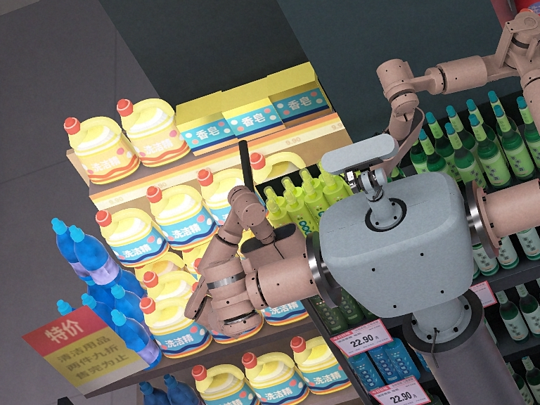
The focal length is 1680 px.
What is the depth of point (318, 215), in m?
4.123
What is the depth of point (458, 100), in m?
4.042
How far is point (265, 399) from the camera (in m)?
4.820
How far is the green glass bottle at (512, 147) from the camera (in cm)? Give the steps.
Real size ~ 5.1 cm
Endpoints: (504, 151), (524, 142)
Size in the image = sqrt((524 - 504)**2 + (151 - 142)**2) = 22 px
Distance from the camera = focal length * real size / size in the image = 1680 * 5.1 / 22 = 389.5 cm
